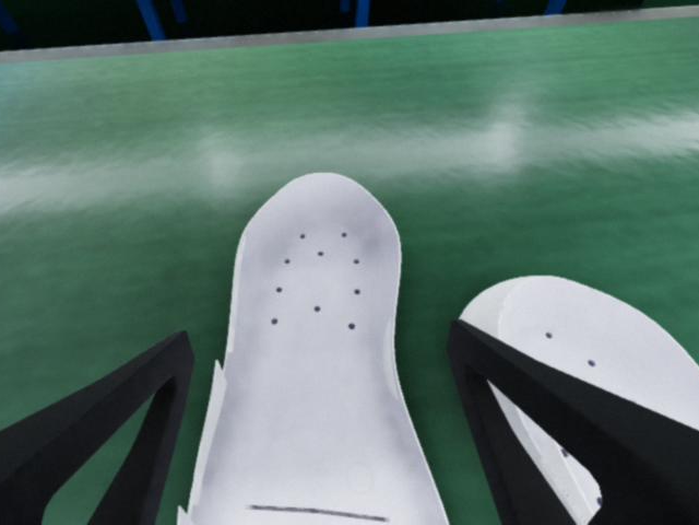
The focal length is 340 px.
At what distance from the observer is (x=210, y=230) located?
211 millimetres

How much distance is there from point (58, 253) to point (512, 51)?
16.83 inches

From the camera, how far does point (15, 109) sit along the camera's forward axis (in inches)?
10.59

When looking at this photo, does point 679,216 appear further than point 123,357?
Yes

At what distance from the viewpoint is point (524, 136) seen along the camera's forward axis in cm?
27.7

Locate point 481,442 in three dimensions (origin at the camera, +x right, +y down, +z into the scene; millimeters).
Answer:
(37, 52, 100)

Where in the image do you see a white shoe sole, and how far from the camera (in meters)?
(332, 327), 0.164 meters

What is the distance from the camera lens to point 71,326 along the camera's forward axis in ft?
0.56

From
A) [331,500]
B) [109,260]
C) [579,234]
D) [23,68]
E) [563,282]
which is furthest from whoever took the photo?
[23,68]

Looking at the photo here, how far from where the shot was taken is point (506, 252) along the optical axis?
0.21m

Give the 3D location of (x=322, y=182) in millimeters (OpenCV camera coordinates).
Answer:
(-16, -45, 190)

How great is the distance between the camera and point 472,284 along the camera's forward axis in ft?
0.66

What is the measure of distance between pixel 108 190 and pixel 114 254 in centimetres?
5.9

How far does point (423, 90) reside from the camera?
1.009ft

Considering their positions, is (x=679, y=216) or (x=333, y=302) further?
(x=679, y=216)

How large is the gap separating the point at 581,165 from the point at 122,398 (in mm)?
307

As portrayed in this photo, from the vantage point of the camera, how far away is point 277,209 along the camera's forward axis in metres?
0.18

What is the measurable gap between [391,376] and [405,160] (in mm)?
168
